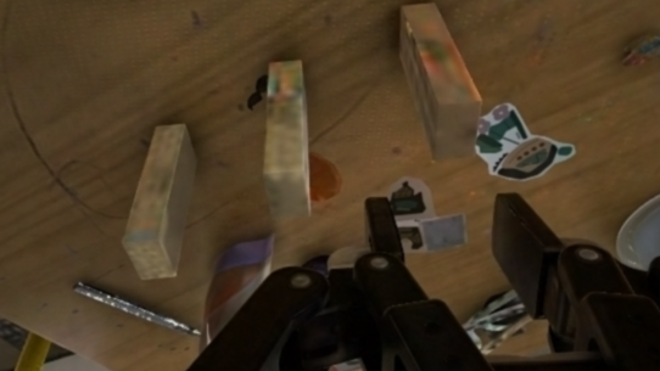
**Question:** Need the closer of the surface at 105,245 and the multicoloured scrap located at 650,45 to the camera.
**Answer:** multicoloured scrap located at 650,45

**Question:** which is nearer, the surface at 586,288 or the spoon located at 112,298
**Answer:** surface at 586,288

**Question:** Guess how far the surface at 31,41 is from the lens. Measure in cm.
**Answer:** 22.9

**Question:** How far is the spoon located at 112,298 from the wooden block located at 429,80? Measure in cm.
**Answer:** 27.1

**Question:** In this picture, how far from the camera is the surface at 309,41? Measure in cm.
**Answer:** 23.6

